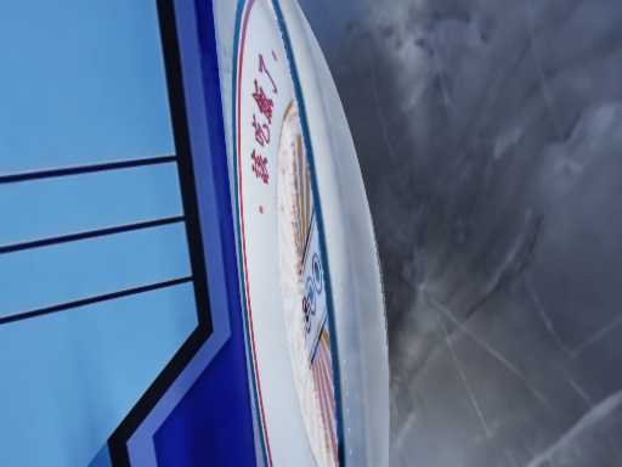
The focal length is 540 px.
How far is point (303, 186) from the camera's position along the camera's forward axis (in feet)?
0.512

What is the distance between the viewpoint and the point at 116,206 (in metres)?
0.291

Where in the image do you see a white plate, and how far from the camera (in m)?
[309,325], 0.165 m

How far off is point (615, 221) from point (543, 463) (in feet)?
0.192

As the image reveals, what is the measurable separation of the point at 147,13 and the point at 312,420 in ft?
0.714

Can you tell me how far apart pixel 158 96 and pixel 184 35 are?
0.115 ft

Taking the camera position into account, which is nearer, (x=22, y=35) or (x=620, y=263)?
(x=620, y=263)

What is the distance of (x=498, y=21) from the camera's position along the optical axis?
109 millimetres

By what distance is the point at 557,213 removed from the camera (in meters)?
0.104

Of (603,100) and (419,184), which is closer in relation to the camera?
(603,100)

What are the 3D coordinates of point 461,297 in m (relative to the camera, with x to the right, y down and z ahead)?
(0.037, 0.016, 0.133)

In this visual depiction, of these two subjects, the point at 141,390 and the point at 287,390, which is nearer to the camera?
the point at 287,390

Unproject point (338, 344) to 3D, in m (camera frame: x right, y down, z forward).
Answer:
(0.004, 0.015, 0.073)

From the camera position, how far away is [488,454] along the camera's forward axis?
134 mm

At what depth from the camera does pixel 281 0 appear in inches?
3.75

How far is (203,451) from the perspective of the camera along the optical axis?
13.97 inches

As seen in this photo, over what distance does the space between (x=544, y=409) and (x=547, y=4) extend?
8.2 cm

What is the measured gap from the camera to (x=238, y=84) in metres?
0.198
